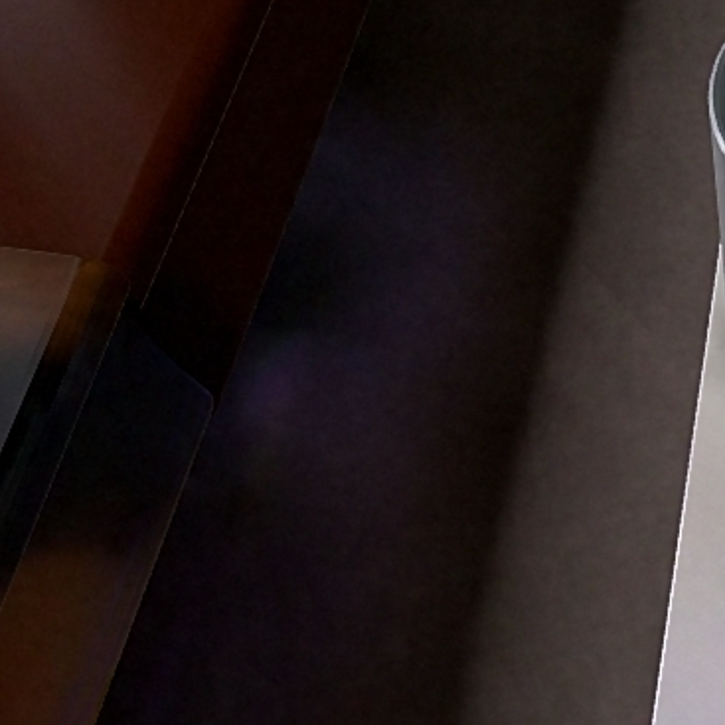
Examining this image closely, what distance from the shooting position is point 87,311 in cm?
58.4

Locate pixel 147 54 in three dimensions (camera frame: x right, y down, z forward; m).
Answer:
(-0.123, -0.178, 0.682)

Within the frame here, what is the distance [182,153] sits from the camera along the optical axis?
2.122ft

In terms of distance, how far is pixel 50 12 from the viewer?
71.6 cm

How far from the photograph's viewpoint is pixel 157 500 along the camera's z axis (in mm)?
664

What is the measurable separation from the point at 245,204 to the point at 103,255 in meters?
0.150

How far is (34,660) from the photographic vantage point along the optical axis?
0.588 metres

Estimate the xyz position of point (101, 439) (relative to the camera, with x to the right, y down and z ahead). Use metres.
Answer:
(-0.140, 0.043, 0.626)

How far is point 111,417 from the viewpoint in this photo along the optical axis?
63.2 cm

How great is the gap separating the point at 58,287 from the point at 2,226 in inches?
2.78

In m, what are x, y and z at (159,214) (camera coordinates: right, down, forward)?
(-0.108, -0.079, 0.629)

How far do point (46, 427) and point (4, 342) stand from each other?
0.053m

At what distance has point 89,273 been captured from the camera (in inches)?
23.31

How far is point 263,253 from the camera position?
2.478 ft

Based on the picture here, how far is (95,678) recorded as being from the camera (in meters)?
0.623
